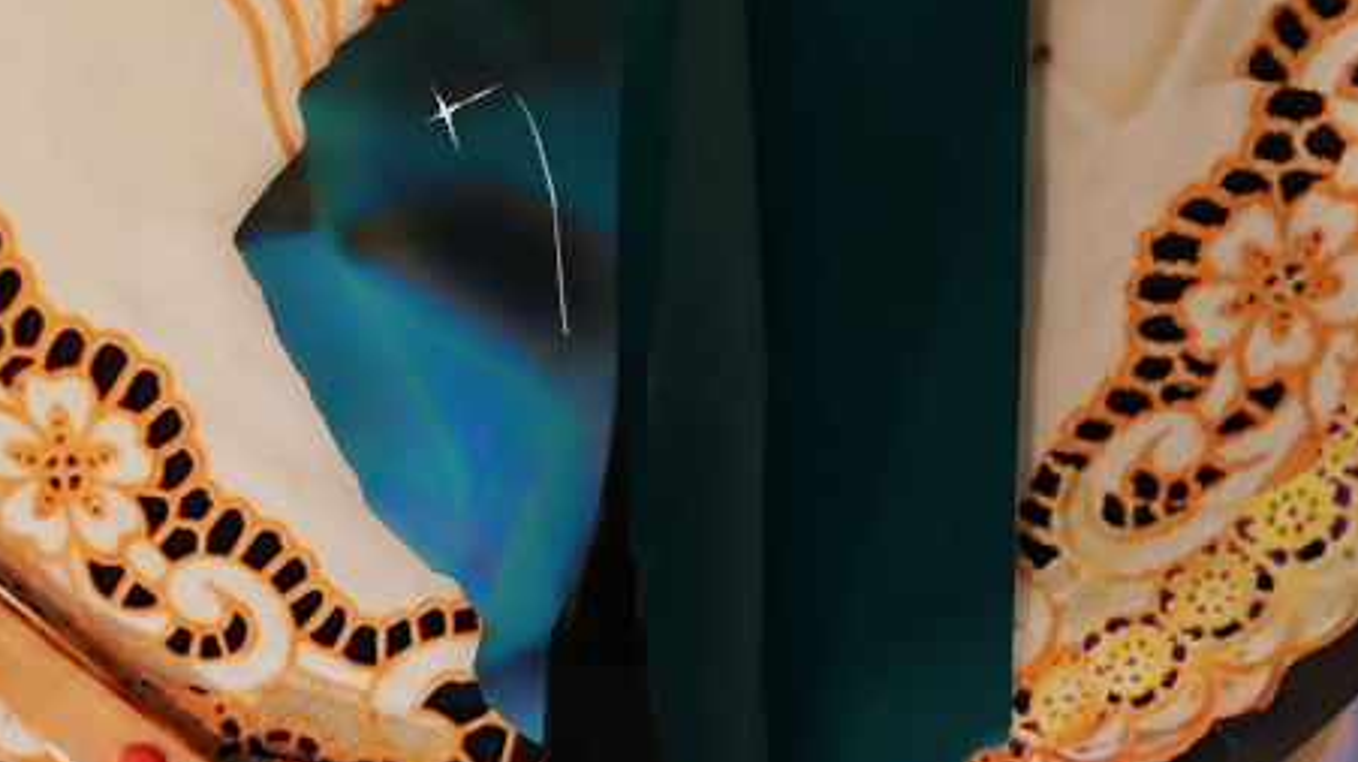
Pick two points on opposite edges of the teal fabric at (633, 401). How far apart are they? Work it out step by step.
True size ≈ 13.4 cm
Edge pixels: (310, 396), (1017, 409)
Apparent size = sqrt((1017 - 310)^2 + (409 - 396)^2) = 707 px
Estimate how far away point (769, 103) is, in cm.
13.5
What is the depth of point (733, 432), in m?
0.11
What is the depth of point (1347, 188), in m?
0.19
